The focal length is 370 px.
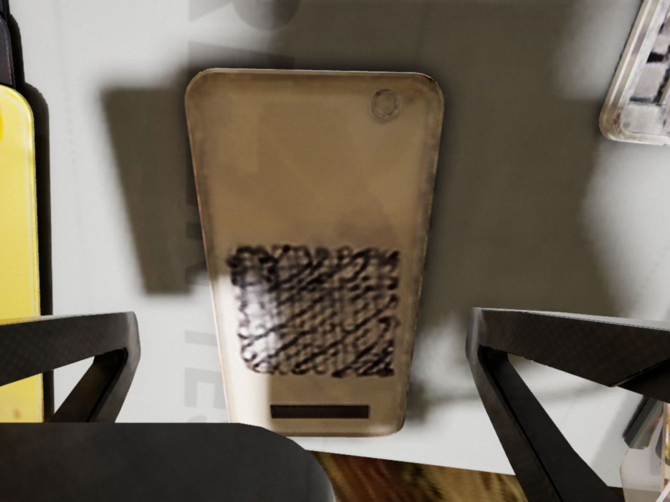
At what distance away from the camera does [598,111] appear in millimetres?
110

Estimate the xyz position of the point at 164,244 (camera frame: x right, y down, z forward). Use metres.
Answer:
(-0.057, -0.002, 0.120)

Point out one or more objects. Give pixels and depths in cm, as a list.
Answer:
- gold phone back cover [275,228]: 11.5 cm

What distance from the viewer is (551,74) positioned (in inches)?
4.16

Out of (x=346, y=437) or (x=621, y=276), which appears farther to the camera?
(x=346, y=437)

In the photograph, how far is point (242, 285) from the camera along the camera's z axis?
124 mm

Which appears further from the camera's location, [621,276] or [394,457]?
[394,457]

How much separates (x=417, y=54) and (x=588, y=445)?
17.3 cm

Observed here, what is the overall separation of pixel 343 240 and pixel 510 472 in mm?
138

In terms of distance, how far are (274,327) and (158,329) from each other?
0.044m

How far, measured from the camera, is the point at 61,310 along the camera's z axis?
0.423 feet

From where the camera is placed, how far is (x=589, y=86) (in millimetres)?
107

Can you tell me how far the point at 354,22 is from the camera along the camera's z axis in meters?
0.098

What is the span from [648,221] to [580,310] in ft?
0.116

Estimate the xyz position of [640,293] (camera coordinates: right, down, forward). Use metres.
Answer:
(0.105, 0.015, 0.136)

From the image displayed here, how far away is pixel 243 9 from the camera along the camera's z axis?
3.74 inches

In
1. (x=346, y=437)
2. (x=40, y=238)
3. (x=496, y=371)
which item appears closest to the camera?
(x=496, y=371)

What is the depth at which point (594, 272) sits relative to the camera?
131mm
